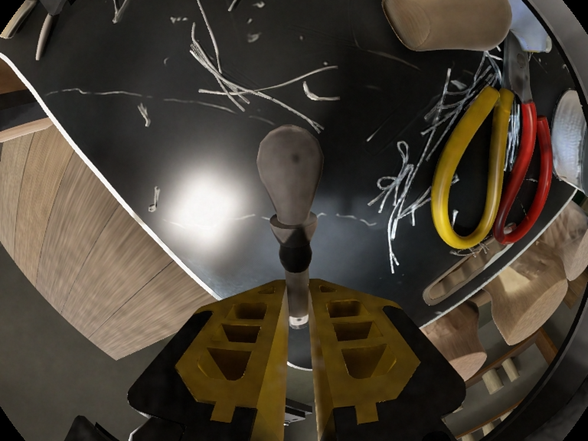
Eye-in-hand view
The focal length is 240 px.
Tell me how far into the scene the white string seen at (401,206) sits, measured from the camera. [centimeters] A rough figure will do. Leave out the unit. 13
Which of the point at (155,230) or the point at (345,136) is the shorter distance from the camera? point at (345,136)
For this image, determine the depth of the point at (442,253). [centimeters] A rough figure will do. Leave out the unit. 15
